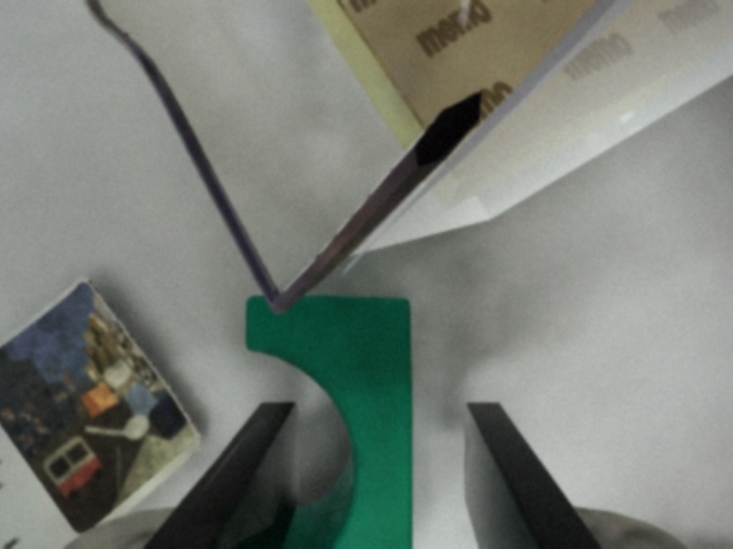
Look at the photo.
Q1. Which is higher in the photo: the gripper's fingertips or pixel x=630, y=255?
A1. Pixel x=630, y=255

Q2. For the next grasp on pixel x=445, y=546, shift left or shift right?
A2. Right

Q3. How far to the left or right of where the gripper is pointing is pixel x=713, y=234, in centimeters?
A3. 8.9 cm to the right

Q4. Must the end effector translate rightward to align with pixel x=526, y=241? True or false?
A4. True

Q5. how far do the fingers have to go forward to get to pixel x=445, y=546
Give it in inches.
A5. Around 0.3 in

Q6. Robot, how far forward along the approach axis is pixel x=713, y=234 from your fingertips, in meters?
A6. Around 0.025 m

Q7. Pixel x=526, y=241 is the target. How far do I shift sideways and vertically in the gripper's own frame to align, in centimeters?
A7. 3.8 cm to the right; 4.2 cm up

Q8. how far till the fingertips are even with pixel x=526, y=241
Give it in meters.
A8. Around 0.024 m

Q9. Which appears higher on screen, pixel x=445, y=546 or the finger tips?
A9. The finger tips

